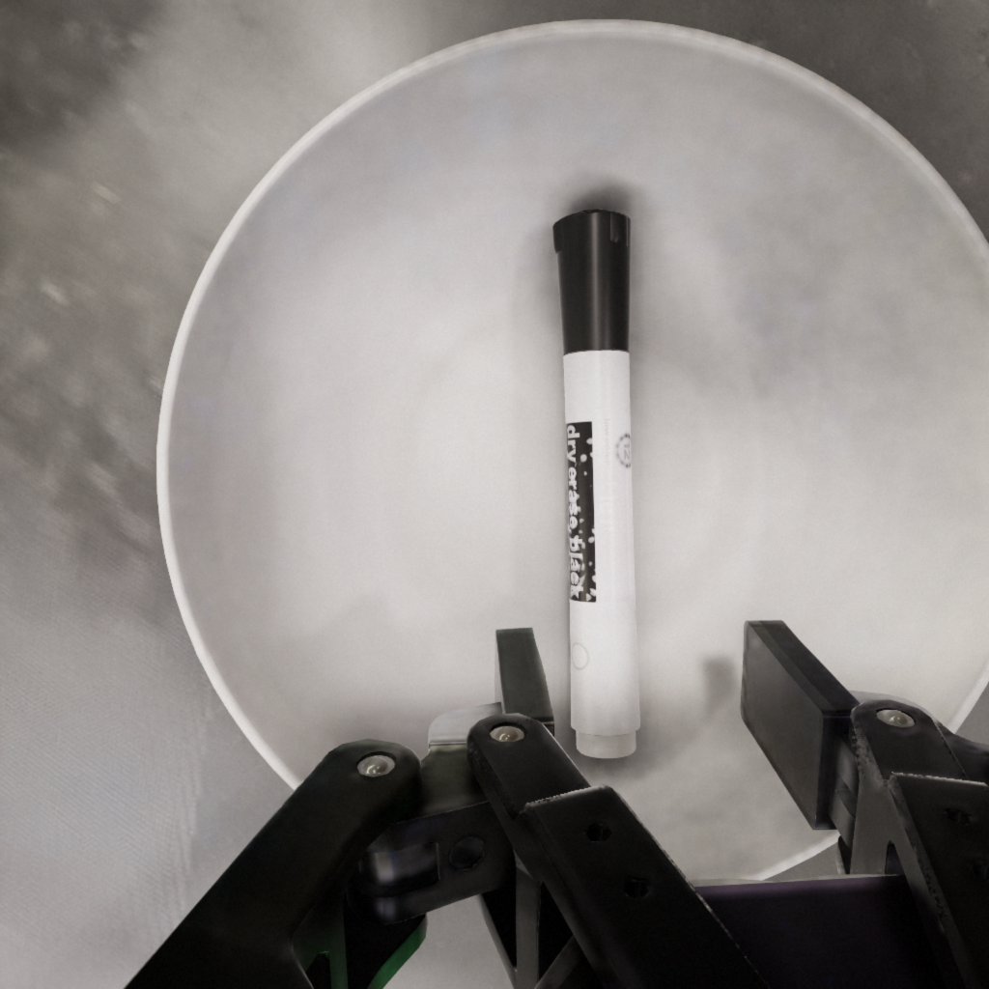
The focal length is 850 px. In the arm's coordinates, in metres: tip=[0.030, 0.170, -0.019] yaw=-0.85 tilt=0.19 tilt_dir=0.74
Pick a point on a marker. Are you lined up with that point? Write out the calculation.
Marker: pixel (593, 430)
Going straight down, the gripper lands at: (613, 636)
Error right in the image ≈ -0.003 m
Error up in the image ≈ 0.048 m
Image right, in the arm's axes = (cos(yaw), sin(yaw)) = (cos(-0.85), sin(-0.85)) = (0.660, -0.751)
Image up, in the arm's axes = (-sin(yaw), cos(yaw)) = (0.751, 0.660)
Move = error right * image right + error up * image up = -0.003 * (0.660, -0.751) + 0.048 * (0.751, 0.660) = (0.034, 0.034) m
New position = tip + move = (0.030, 0.170) + (0.034, 0.034) = (0.064, 0.204) m
Length of the move = sqrt(0.034^2 + 0.034^2) = 0.048 m
Lined up (within 0.02 m)? 0.048 >= 0.02, so no
